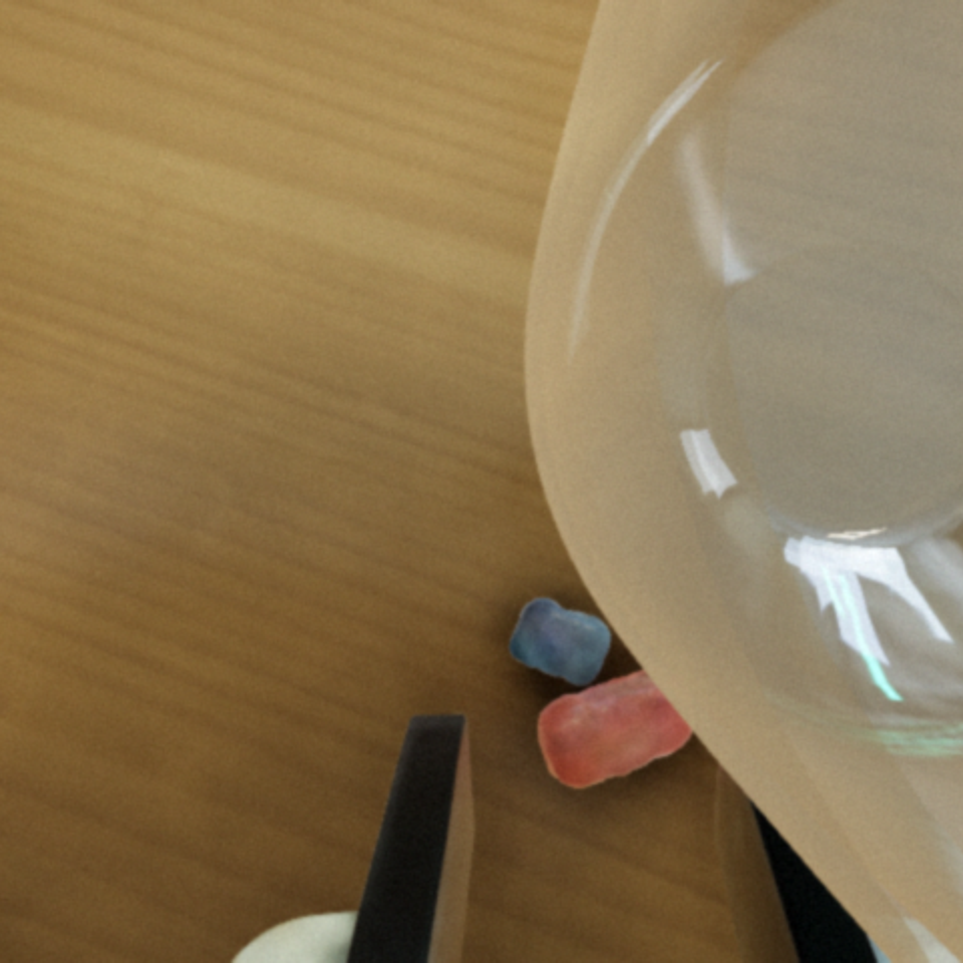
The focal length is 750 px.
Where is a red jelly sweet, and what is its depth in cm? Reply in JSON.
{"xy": [588, 725], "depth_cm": 10.8}
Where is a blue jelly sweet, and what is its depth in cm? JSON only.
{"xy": [578, 640], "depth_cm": 11.8}
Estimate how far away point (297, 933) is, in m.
0.070
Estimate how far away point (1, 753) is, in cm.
13.3
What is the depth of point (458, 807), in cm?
8.7
